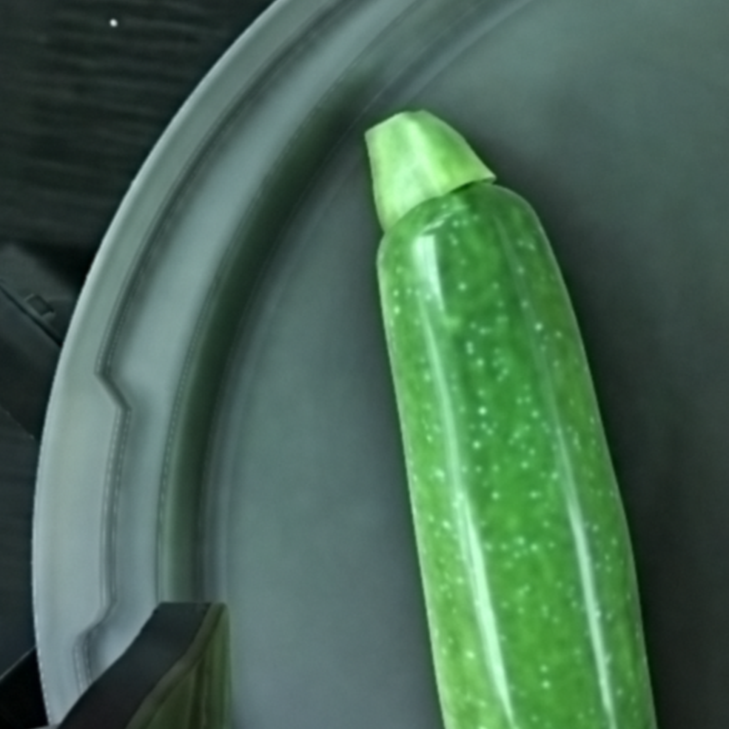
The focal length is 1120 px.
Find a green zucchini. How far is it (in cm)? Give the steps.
Location: (517, 506)
Endpoints: (410, 494), (611, 463)
Size in pixels = sqrt((611 - 410)^2 + (494 - 463)^2) = 203 px
Real size: about 3.8 cm
Depth = focal length * real size / size in pixels = 1120 * 3.8 / 203 = 21.0 cm
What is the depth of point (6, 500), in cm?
100.2
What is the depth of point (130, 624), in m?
0.230
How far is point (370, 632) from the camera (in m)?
0.236
